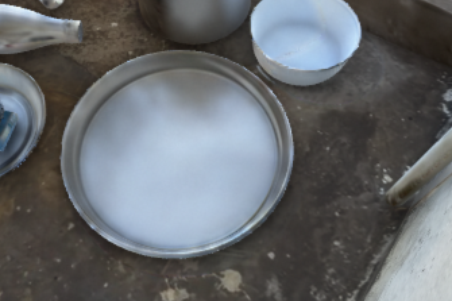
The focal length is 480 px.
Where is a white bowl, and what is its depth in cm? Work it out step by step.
Location: (288, 51)
Opposite edges: (250, 35), (361, 35)
Size in pixels = 361 − 250 = 111 px
True size ≈ 14.4 cm
Depth = focal length × true size / size in pixels = 480 × 14.4 / 111 = 62.3 cm
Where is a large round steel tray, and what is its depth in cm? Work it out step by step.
Location: (172, 130)
Opposite edges: (61, 154), (292, 154)
Size in pixels = 292 − 61 = 231 px
True size ≈ 28.2 cm
Depth = focal length × true size / size in pixels = 480 × 28.2 / 231 = 58.6 cm
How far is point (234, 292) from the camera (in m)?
0.515
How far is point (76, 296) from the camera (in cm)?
51.9
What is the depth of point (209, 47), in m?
0.684
